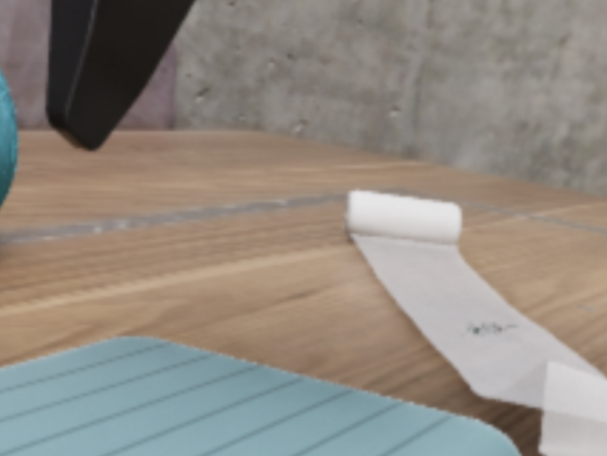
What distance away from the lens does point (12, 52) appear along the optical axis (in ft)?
2.98

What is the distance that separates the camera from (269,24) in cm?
118.7

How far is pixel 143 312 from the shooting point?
17.17 inches

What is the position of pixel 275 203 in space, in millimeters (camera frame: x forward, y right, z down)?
(738, -16, -13)

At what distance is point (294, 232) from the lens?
647mm

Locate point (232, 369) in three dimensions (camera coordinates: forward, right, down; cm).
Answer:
(21.1, -1.1, 2.2)

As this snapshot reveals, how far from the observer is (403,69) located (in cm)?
112.9

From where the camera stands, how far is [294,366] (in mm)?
392

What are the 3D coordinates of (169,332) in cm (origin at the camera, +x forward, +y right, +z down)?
(41.4, -4.2, 3.3)

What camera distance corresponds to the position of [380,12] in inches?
44.68

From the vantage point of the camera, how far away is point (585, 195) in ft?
3.39

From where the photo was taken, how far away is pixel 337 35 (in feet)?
3.79
